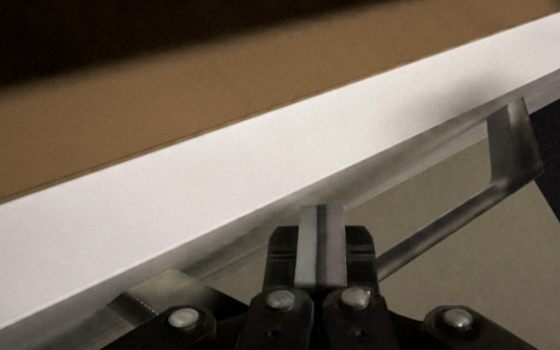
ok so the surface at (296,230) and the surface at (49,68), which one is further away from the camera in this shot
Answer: It's the surface at (49,68).
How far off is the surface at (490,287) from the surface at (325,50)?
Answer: ~119.7 cm
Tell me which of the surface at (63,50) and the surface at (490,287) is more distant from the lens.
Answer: The surface at (490,287) is farther.
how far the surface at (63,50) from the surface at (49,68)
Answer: It's about 1.2 cm.
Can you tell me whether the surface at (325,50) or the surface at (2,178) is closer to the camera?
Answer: That would be the surface at (2,178).
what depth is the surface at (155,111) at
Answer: About 34.6 cm from the camera.
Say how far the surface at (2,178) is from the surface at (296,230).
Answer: Close to 16.2 cm.
